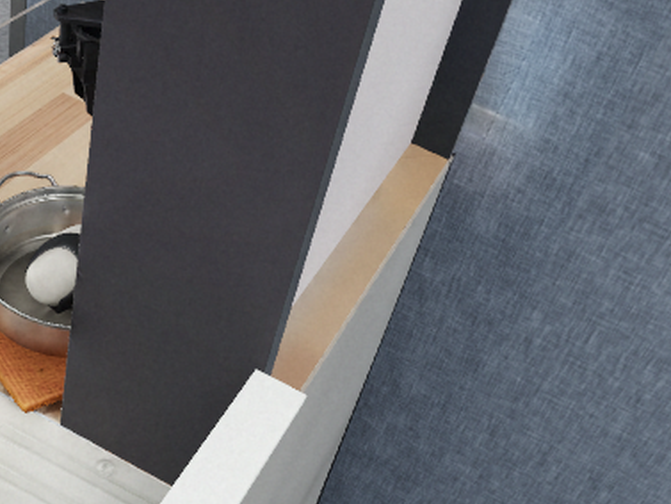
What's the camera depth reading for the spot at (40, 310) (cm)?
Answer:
Its depth is about 49.8 centimetres.
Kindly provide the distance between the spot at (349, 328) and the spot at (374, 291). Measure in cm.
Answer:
Close to 4.6 centimetres.
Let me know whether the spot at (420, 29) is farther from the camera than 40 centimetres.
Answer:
Yes.
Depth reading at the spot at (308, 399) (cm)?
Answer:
It's 56.4 centimetres away.
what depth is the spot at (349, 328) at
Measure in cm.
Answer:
That's 59.6 centimetres.
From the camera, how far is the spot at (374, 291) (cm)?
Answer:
Approximately 63.3 centimetres.
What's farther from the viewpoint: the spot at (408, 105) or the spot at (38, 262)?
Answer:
The spot at (408, 105), it's more distant.
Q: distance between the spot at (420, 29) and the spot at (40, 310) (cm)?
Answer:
I get 25.2 centimetres.
